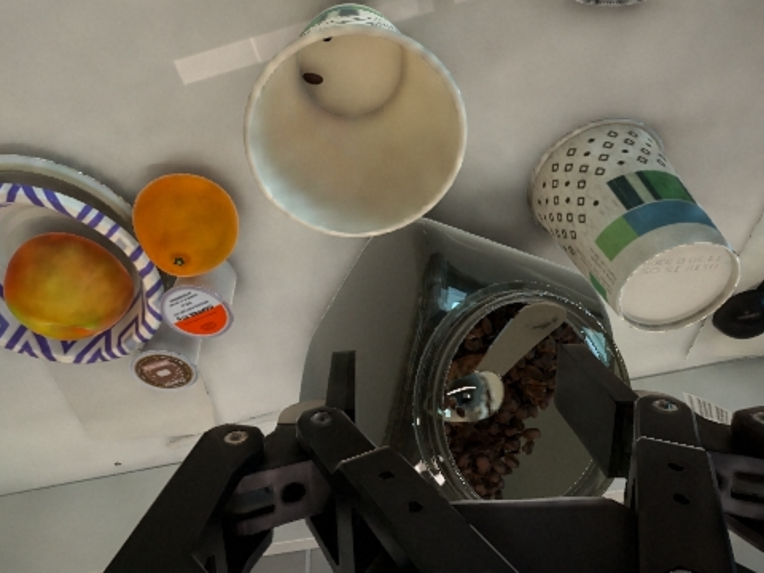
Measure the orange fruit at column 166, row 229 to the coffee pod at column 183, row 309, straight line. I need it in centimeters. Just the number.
7.1
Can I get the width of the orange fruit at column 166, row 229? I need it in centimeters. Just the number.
6.1
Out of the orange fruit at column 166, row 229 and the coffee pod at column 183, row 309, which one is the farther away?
coffee pod
